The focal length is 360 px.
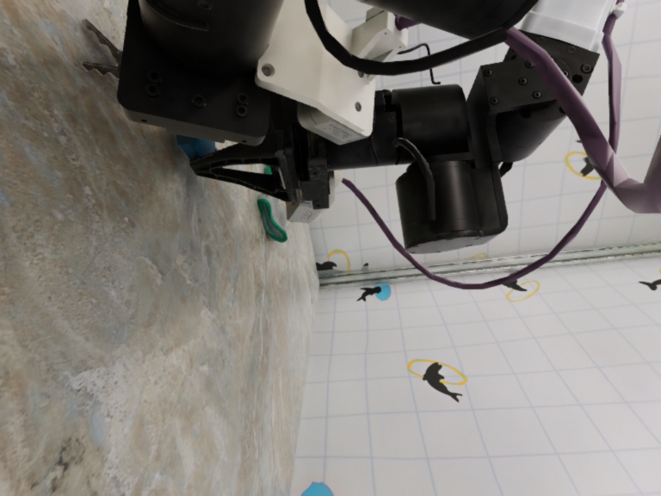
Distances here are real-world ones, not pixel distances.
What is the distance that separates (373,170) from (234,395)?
65.4 centimetres

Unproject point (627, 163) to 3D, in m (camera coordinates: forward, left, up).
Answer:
(0.833, -0.682, 0.194)

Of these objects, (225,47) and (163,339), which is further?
(163,339)

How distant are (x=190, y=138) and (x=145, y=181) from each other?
0.156 ft

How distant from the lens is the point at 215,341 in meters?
0.305

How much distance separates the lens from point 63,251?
16.3 centimetres

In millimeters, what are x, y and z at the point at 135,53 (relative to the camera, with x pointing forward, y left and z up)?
(157, 84, 84)

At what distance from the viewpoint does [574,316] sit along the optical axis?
75.6 centimetres

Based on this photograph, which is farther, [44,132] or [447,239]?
[447,239]

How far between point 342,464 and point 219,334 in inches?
14.07

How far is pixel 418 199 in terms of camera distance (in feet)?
0.831

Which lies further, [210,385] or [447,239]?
[210,385]

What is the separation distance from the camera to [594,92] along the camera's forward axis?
773 mm

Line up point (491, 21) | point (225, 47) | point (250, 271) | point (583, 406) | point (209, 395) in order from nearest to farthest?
point (491, 21) → point (225, 47) → point (209, 395) → point (250, 271) → point (583, 406)

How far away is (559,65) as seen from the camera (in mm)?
242

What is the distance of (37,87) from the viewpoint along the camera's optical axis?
159mm

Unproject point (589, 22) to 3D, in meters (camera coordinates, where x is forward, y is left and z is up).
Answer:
(0.255, -0.182, 0.158)

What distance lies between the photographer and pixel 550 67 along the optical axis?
145 mm

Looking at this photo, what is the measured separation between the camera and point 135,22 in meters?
0.157

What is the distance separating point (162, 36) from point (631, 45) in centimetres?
95.1

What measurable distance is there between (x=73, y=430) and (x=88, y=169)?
122 mm

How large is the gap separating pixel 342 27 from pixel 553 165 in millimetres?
830

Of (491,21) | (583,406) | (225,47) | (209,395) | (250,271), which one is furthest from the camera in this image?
(583,406)
